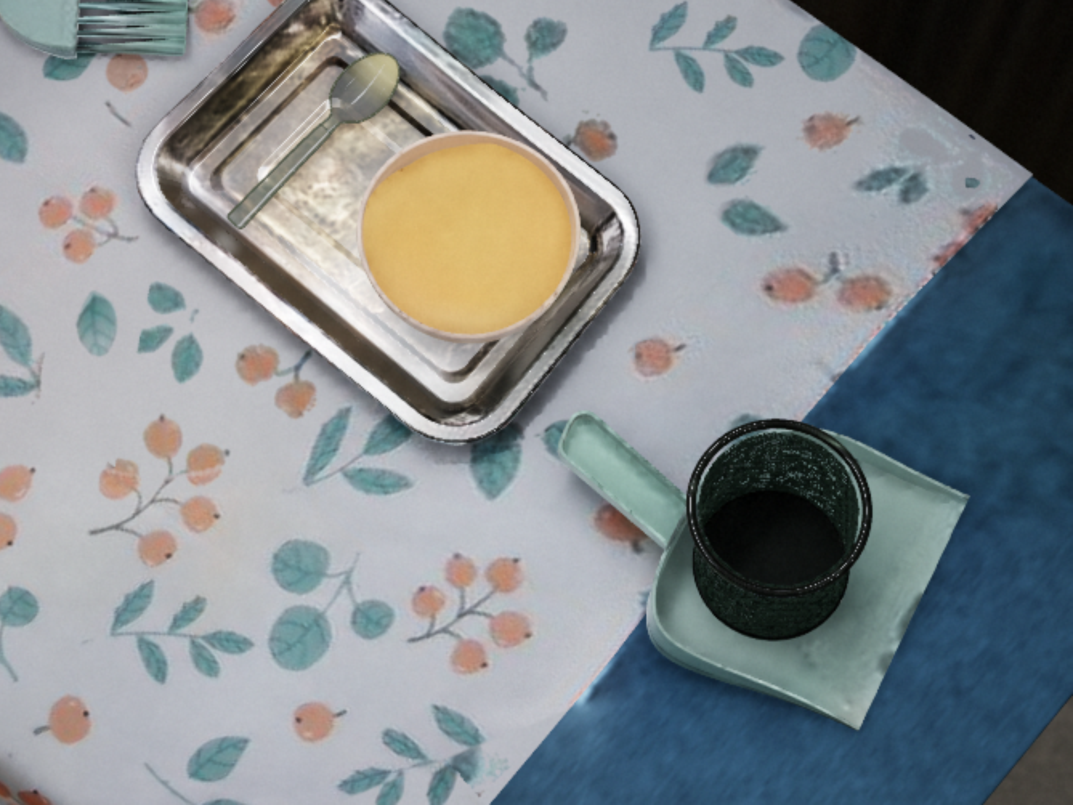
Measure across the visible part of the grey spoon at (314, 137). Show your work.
Physical span ≈ 13.1 cm
Opposite edges: (231, 221), (395, 57)
Span in the image = √((395 − 231)² + (221 − 57)²) = 232 px
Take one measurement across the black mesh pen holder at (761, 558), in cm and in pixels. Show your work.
Physical span ≈ 9.1 cm
Opposite edges: (690, 529), (870, 529)
Span in the image = 870 − 690 = 180 px
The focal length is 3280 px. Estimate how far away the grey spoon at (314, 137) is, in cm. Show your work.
Depth = focal length × physical span ÷ span in the image = 3280 × 13.1 ÷ 232 = 185.2 cm
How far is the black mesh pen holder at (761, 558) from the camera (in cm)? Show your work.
Depth = focal length × physical span ÷ span in the image = 3280 × 9.1 ÷ 180 = 165.8 cm
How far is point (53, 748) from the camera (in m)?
1.703
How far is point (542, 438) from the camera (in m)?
1.762
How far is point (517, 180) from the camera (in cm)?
176.2
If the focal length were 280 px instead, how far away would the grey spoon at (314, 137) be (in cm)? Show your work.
Depth = focal length × physical span ÷ span in the image = 280 × 13.1 ÷ 232 = 15.8 cm
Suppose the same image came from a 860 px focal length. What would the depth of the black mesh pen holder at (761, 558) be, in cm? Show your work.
Depth = focal length × physical span ÷ span in the image = 860 × 9.1 ÷ 180 = 43.5 cm
